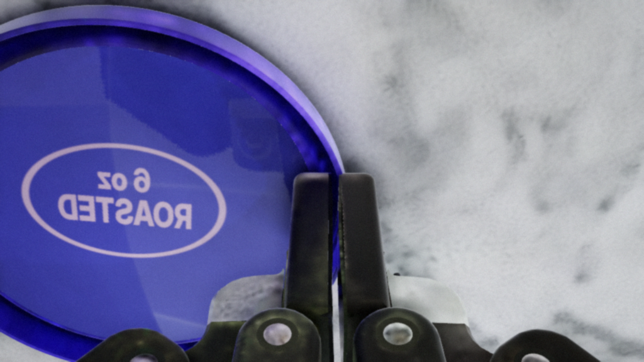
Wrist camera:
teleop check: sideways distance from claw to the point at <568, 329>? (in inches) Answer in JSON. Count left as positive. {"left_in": -2.2}
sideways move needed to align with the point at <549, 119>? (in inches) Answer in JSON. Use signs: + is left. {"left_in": -1.6}
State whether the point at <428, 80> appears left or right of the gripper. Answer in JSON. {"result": "right"}
